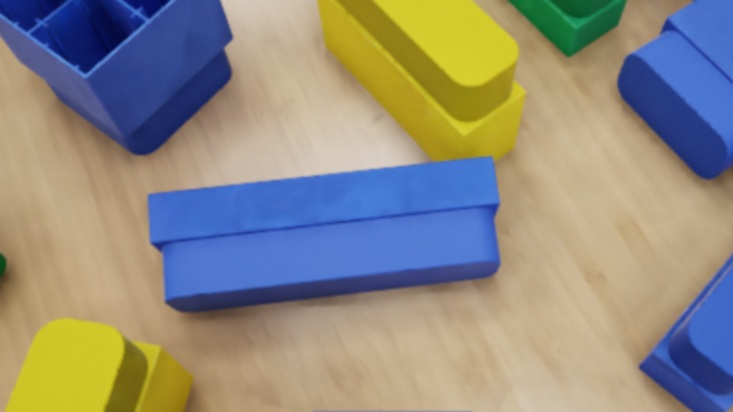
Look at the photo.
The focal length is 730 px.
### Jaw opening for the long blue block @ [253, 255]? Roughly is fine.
0.05 meters

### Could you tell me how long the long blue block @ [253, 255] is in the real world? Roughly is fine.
0.12 meters

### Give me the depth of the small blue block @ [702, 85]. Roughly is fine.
0.29 meters

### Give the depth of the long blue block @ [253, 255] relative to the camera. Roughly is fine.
0.26 meters

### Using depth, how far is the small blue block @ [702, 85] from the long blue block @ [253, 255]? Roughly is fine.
0.19 meters

